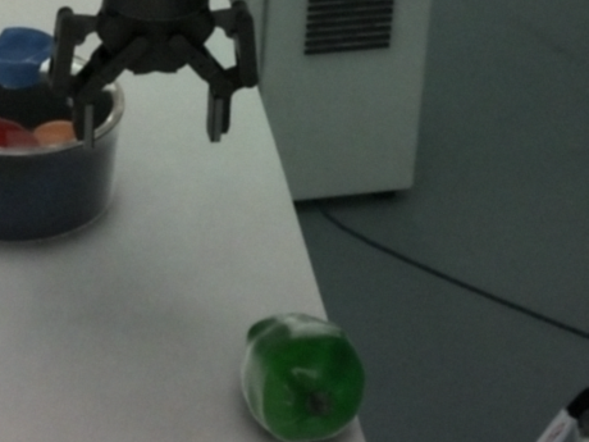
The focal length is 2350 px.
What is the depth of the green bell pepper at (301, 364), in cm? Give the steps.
True span ≈ 9.1 cm
Edge pixels: (296, 312), (310, 440)
Span in pixels = √((310 − 296)² + (440 − 312)²) = 129 px
Distance from the camera = focal length × true span ÷ span in pixels = 2350 × 9.1 ÷ 129 = 165.8 cm
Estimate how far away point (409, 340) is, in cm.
302.7
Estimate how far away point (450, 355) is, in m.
3.00
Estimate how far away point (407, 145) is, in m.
3.27
